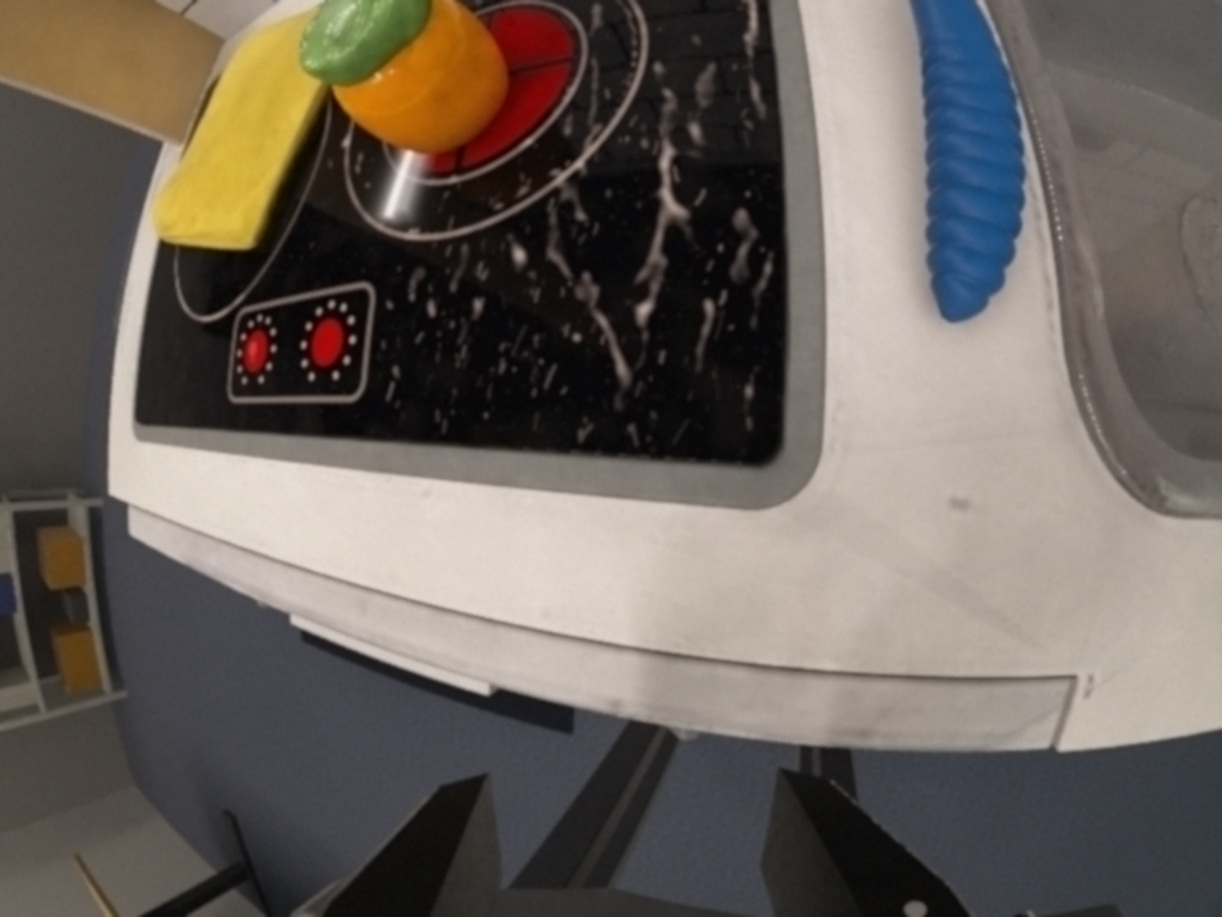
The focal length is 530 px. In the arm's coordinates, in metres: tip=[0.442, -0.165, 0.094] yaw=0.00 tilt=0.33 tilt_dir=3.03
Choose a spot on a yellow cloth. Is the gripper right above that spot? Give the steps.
Yellow cloth: pixel (250, 115)
Spot straight below the gripper: (695, 697)
Gap right in the picture: about -0.161 m
Gap up in the picture: about 0.199 m
Picture right, in the arm's axes = (cos(yaw), sin(yaw)) = (cos(0.00), sin(0.00)) = (1.000, 0.000)
Picture up, in the arm's axes = (-sin(yaw), cos(yaw)) = (0.000, 1.000)
Move = gap right * picture right + gap up * picture up = -0.161 * (1.000, 0.000) + 0.199 * (0.000, 1.000) = (-0.161, 0.199) m
Goal = tip + move = (0.442, -0.165) + (-0.161, 0.199) = (0.281, 0.034) m
Distance to move = sqrt((-0.161)^2 + 0.199^2) = 0.256 m
Lined up (within 0.02 m)? 0.256 >= 0.02, so no
